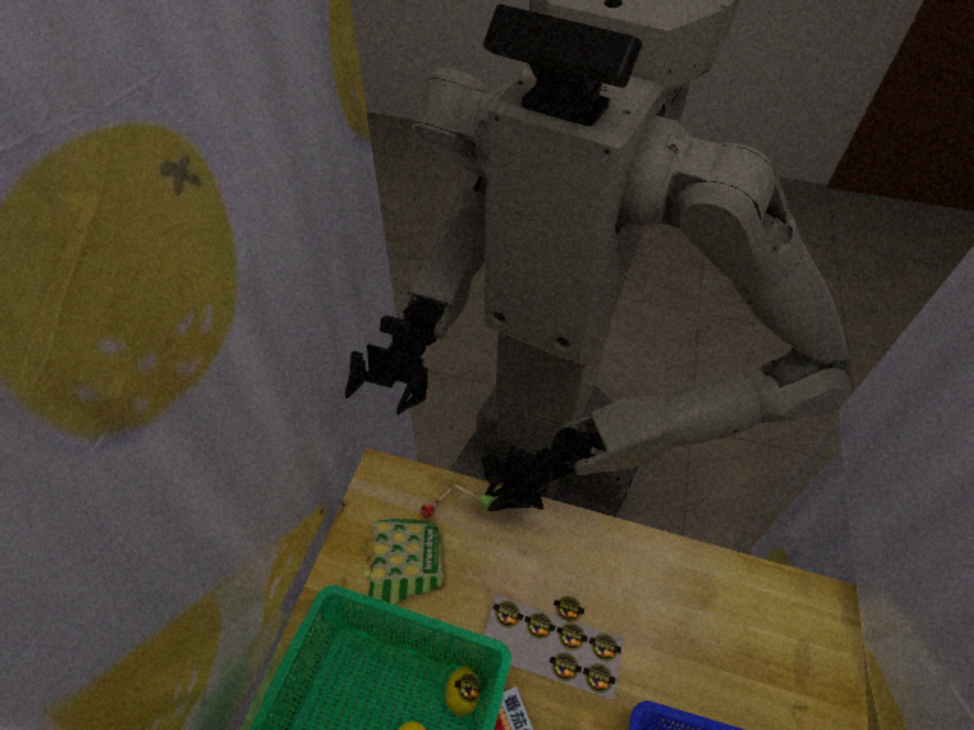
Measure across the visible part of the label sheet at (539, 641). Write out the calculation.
Actual size ≈ 24.3 cm
Endpoints: (487, 623), (619, 669)
Size in the image = √((619 − 487)² + (669 − 623)²) = 140 px
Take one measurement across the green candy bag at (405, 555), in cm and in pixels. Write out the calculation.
Actual size ≈ 15.5 cm
Endpoints: (405, 518), (405, 598)
Size in the image = 598 − 518 = 80 px
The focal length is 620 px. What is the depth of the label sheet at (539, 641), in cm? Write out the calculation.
Depth = focal length × actual size ÷ size in the image = 620 × 24.3 ÷ 140 = 107.6 cm
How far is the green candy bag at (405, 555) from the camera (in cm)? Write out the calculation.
Depth = focal length × actual size ÷ size in the image = 620 × 15.5 ÷ 80 = 120.1 cm
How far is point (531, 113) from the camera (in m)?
0.781
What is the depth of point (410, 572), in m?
1.185
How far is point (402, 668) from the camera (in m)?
1.087
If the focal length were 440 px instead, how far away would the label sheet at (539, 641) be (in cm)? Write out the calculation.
Depth = focal length × actual size ÷ size in the image = 440 × 24.3 ÷ 140 = 76.4 cm
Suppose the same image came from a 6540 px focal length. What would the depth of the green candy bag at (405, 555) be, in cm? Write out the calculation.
Depth = focal length × actual size ÷ size in the image = 6540 × 15.5 ÷ 80 = 1267.1 cm
